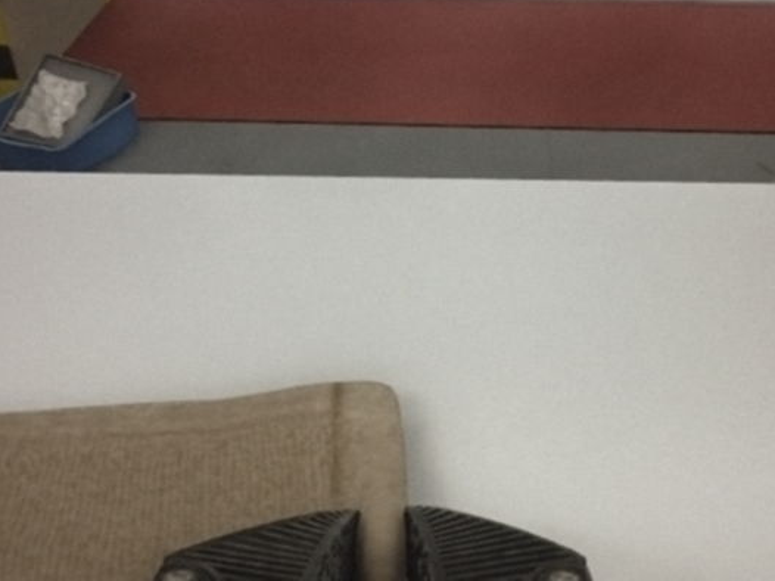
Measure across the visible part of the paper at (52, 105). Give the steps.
True size ~ 10.1 cm
Edge pixels: (31, 92), (70, 117)
Size in pixels = sqrt((70 - 31)**2 + (117 - 92)**2) = 46 px
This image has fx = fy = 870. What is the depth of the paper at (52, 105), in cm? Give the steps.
Distance from the camera = focal length * true size / size in pixels = 870 * 10.1 / 46 = 191.0 cm
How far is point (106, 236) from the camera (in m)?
0.309
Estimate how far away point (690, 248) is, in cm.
30.6
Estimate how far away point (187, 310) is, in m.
0.279
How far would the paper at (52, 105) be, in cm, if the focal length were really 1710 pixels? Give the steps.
Distance from the camera = focal length * true size / size in pixels = 1710 * 10.1 / 46 = 375.5 cm
